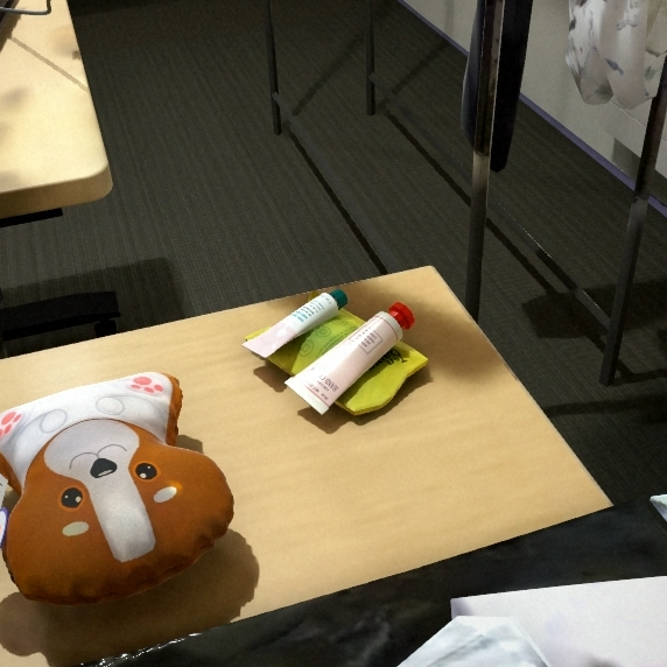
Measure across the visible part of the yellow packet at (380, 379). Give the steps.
True span ~ 2.0 cm
Opposite edges: (369, 368), (395, 394)
Span in the image = sqrt((395 - 369)**2 + (394 - 368)**2) = 37 px
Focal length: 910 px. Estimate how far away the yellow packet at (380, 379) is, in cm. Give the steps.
Distance = focal length * true span / span in the image = 910 * 2.0 / 37 = 49.2 cm
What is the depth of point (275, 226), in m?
2.141
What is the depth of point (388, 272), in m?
1.957
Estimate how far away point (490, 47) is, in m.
1.150
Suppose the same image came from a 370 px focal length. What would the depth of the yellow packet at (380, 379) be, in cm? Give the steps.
Distance = focal length * true span / span in the image = 370 * 2.0 / 37 = 20.0 cm
